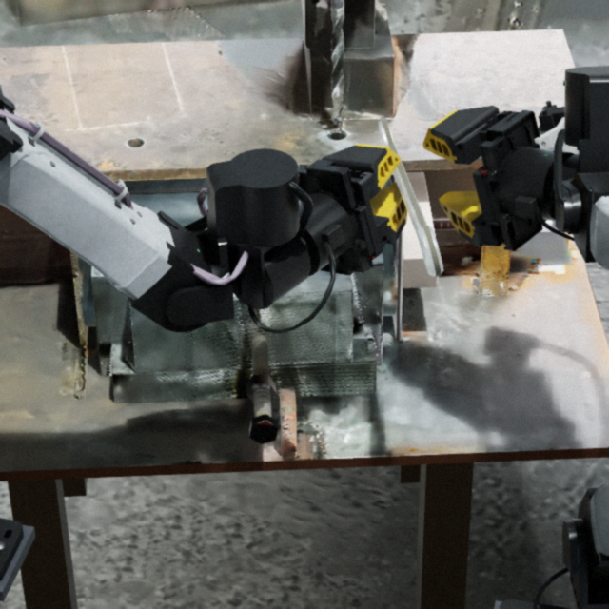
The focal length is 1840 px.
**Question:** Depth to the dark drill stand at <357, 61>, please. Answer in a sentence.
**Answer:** The depth is 5.9 feet.

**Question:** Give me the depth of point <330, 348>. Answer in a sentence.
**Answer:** It's 5.7 feet away.

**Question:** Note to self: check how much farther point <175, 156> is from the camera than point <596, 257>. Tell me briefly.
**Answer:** 1.4 feet farther.

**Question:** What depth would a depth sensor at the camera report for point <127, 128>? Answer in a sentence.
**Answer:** It's 6.0 feet away.

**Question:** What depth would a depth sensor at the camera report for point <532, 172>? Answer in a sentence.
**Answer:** It's 4.9 feet away.

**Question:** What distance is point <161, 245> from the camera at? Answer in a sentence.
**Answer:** I'd estimate 4.8 feet.

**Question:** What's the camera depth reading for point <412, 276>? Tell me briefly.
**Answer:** Somewhere near 5.8 feet.

